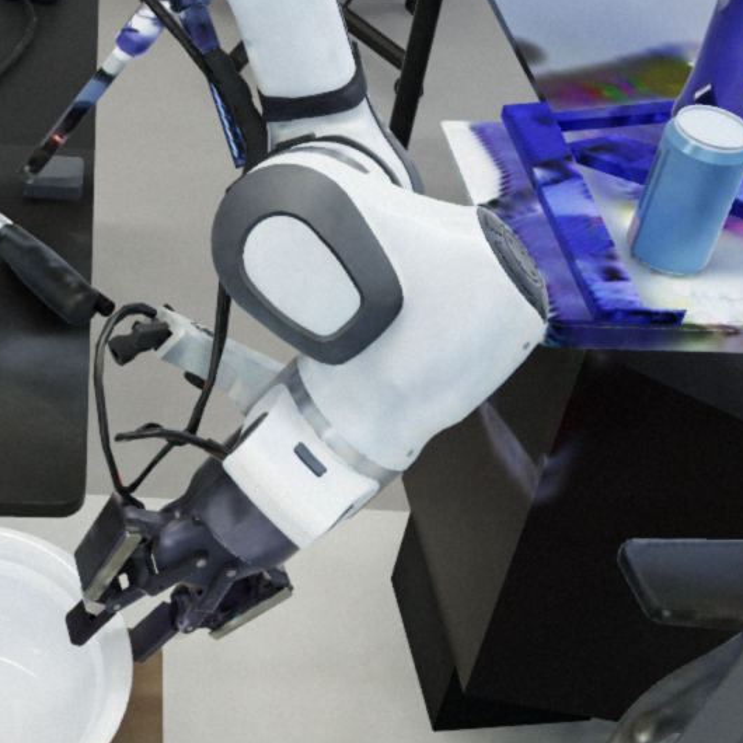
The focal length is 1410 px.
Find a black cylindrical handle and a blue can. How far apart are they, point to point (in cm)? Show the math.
Black cylindrical handle: at (65, 282), depth ≈ 111.3 cm
Blue can: at (701, 154), depth ≈ 114.6 cm
Gap in the image plane ≈ 52.5 cm
Depth gap = 114.6 − 111.3 = 3.3 cm
Straight-line distance = √(gap in the image plane² + depth gap²) = √(52.5² + 3.3²) = 52.6 cm
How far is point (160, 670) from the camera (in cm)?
92.7
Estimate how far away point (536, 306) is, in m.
0.731
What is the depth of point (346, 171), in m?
0.752
